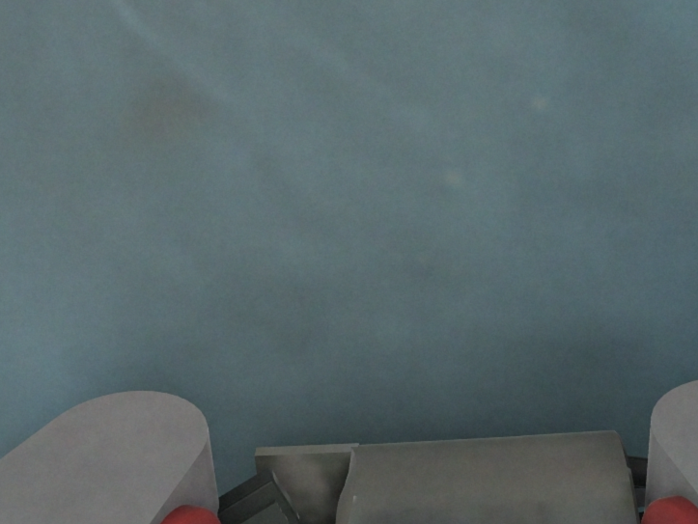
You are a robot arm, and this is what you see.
[INFO] camera depth of pixel (164, 501) (inches): 5
[INFO] camera depth of pixel (688, 452) (inches): 5
[INFO] camera depth of pixel (10, 459) (inches): 5
